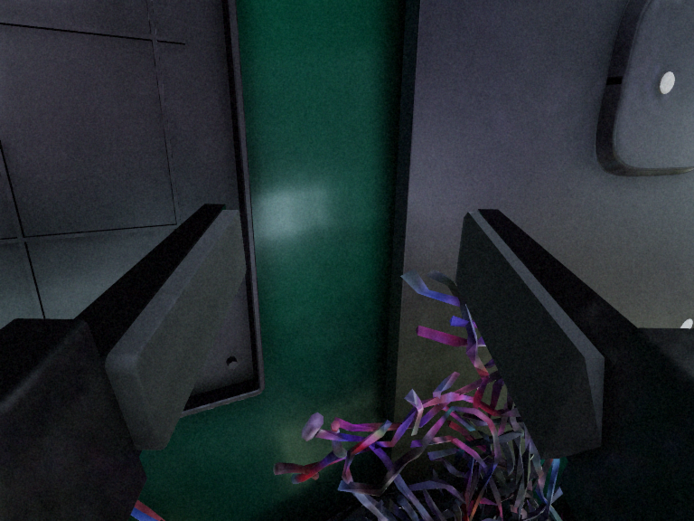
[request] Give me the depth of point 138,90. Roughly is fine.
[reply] 9 cm.
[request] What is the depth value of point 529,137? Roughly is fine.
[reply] 14 cm.
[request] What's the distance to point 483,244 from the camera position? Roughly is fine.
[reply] 6 cm.
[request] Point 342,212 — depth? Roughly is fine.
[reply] 14 cm.
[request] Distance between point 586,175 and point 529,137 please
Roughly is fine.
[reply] 4 cm.
